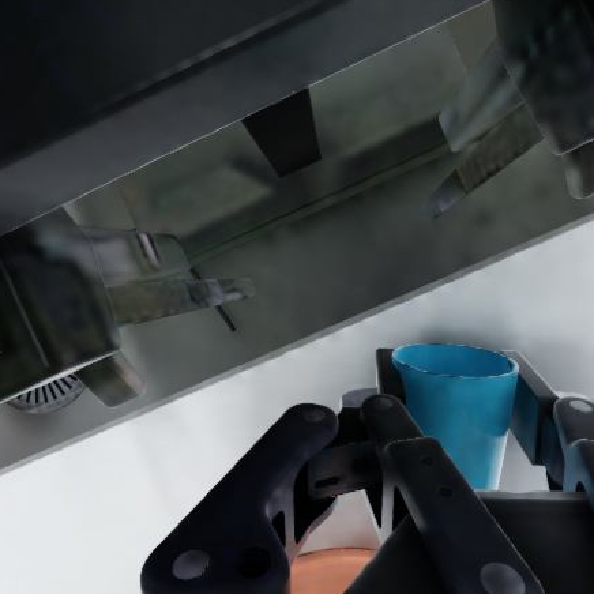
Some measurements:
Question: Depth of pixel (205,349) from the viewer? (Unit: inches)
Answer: About 34.2 inches from the camera.

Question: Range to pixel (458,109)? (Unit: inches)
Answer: I'd say 8.1 inches.

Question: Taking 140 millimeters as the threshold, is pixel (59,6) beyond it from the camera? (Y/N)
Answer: N

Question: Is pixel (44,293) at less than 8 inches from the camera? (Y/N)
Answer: Y

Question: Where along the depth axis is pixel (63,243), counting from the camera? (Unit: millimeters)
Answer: Roughly 145 millimeters from the viewpoint.

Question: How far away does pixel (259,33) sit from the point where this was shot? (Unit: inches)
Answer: Somewhere near 2.7 inches.

